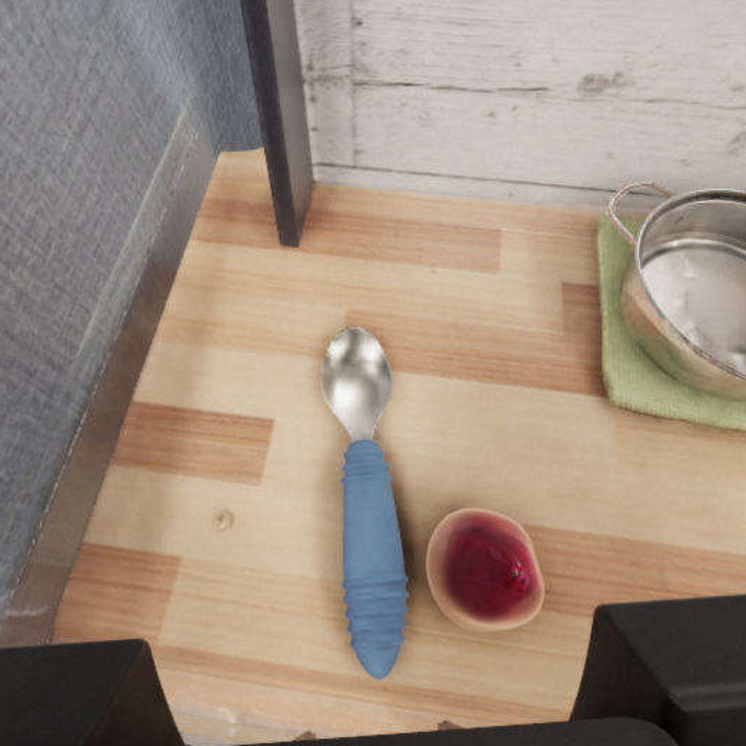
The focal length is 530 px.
As seen by the hand camera, should the hand move up or down to line up on the silver pot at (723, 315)? Move the hand up.
The silver pot sideways from the fingers: how far? Just about 169mm right.
Which vertical way does the arm shift, in its camera's picture, to aim straight at the red rounded cone? Up, toward the red rounded cone.
For the next grasp on the red rounded cone, shift left or shift right? Right for the red rounded cone.
left or right of the gripper, the point at (649, 510)? right
Across and up/down, how far is the point at (246, 416) from where the TCP is pointing? Approximately 52mm left and 45mm up.
Estimate how much forward motion is left before the fingertips come level with the red rounded cone. The red rounded cone: 43mm.
